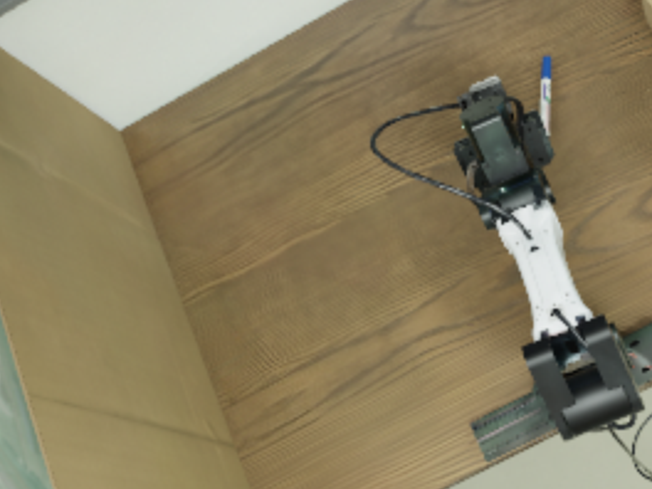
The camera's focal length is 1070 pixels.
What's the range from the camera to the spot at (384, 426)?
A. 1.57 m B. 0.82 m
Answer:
A
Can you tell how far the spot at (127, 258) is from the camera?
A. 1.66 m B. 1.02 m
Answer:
A
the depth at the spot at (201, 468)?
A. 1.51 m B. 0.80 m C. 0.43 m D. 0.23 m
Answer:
A
